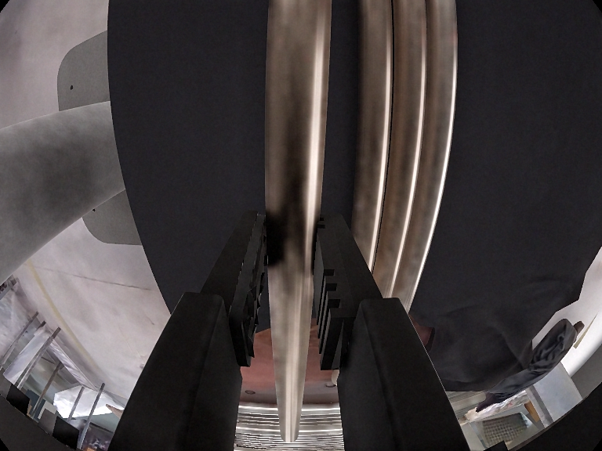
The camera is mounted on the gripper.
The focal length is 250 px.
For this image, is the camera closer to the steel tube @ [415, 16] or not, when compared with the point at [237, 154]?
Yes.

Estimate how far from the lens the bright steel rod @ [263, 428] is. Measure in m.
It's roughly 0.234 metres from the lens.

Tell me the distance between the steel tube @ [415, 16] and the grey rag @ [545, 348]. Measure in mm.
About 432 millimetres, straight-line.

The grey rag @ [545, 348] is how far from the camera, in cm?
It's roughly 21.4 centimetres from the lens.

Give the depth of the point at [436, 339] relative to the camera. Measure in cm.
17.1 centimetres.

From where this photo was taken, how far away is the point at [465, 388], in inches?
It's about 8.5 inches away.

